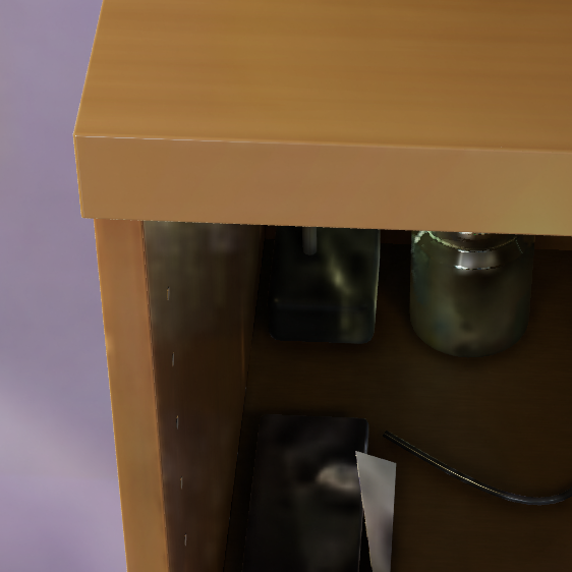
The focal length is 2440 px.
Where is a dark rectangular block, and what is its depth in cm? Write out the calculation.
Position in the image: (291, 462)
Edge pixels: (247, 523), (361, 537)
Apparent size = √((361 - 247)² + (537 - 523)²) = 115 px
Physical size ≈ 5.2 cm
Distance = focal length · physical size / apparent size = 2440 · 5.2 / 115 = 110.3 cm
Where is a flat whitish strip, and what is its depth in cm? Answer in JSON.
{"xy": [375, 484], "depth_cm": 113.0}
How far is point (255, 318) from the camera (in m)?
1.227
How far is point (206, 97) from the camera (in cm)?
74.1
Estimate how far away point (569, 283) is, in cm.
124.4
